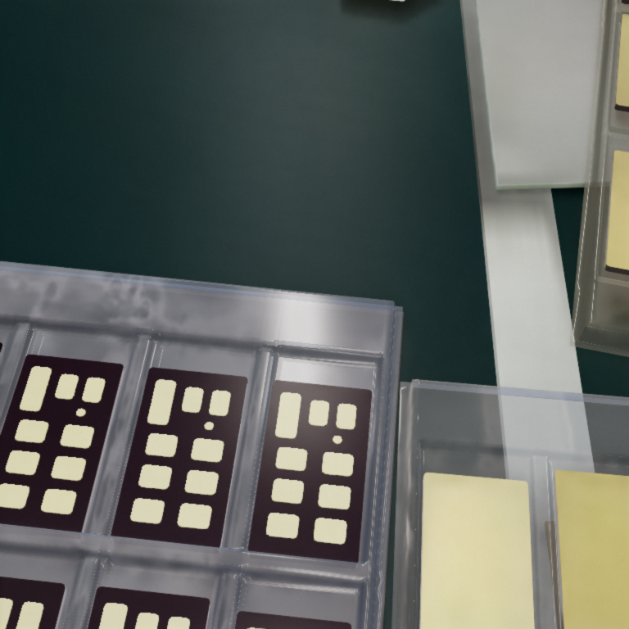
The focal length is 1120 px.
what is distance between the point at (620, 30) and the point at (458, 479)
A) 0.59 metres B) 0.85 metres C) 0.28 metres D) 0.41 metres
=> D
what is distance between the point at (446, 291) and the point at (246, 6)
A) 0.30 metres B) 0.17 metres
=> A
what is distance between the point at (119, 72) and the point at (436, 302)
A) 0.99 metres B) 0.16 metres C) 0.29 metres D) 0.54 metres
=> C
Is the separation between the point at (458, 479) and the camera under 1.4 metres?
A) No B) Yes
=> B
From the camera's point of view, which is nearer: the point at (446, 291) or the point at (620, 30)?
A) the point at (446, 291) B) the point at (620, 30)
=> A
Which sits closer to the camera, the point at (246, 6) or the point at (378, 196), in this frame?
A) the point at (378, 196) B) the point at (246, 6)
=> A
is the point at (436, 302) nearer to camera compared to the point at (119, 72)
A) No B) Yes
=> B
